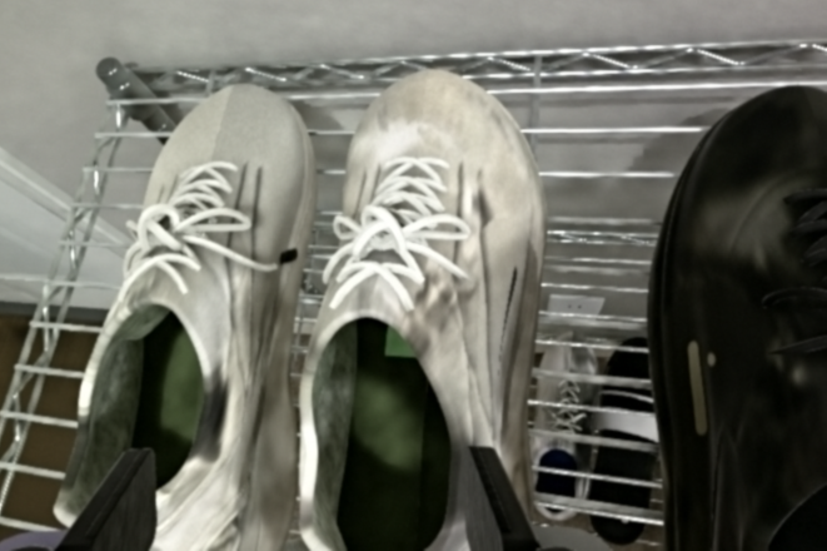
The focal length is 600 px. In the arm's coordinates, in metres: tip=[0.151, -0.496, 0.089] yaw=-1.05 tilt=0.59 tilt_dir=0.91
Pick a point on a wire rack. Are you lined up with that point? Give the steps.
Wire rack: pixel (133, 95)
Where the gripper would land: (405, 488)
Gap right in the image ≈ -0.216 m
Gap up in the image ≈ 0.292 m
Image right, in the arm's axes = (cos(yaw), sin(yaw)) = (cos(-1.05), sin(-1.05)) = (0.498, -0.867)
Image up, in the arm's axes = (-sin(yaw), cos(yaw)) = (0.867, 0.498)
Move = gap right · image right + gap up · image up = -0.216 · (0.498, -0.867) + 0.292 · (0.867, 0.498) = (0.146, 0.333) m
Target = tip + move = (0.151, -0.496) + (0.146, 0.333) = (0.297, -0.163) m
Length of the move = √(0.146² + 0.333²) = 0.364 m
Lined up (within 0.02 m)? 0.364 ≥ 0.02, so no
